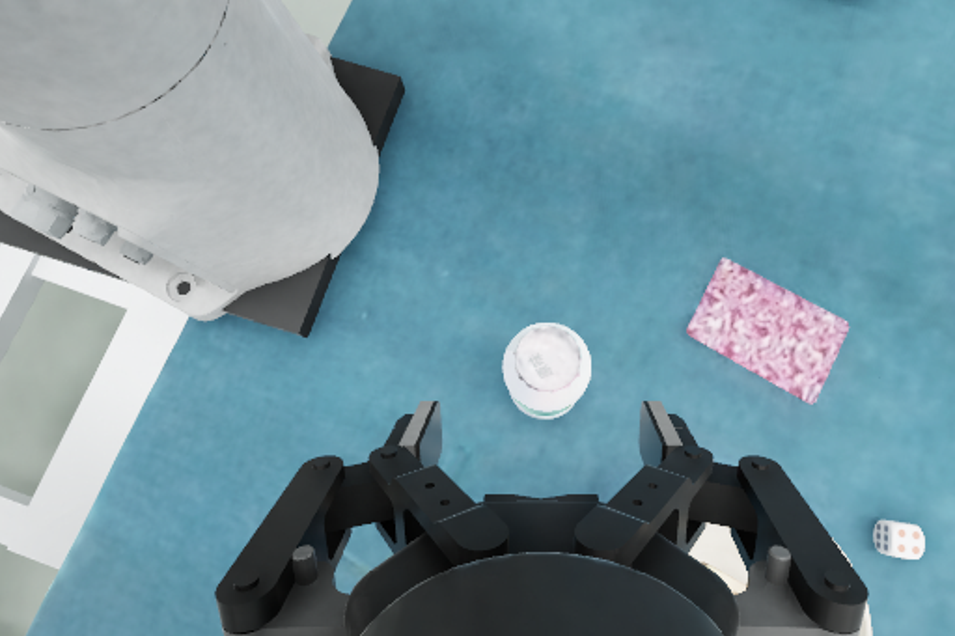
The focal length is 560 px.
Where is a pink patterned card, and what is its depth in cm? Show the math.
Location: (754, 319)
Endpoints: (703, 297), (831, 364)
Span in the image = sqrt((831 - 703)^2 + (364 - 297)^2) = 144 px
True span: about 8.4 cm
Distance = focal length * true span / span in the image = 560 * 8.4 / 144 = 32.7 cm
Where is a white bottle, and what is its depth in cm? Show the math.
Location: (530, 370)
Endpoints: (514, 400), (579, 335)
Span in the image = sqrt((579 - 514)^2 + (400 - 335)^2) = 92 px
True span: about 3.9 cm
Distance = focal length * true span / span in the image = 560 * 3.9 / 92 = 23.7 cm
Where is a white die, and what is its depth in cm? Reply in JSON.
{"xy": [888, 541], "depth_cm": 30.1}
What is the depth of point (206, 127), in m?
0.220
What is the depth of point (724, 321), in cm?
33.6
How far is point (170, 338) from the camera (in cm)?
87.9
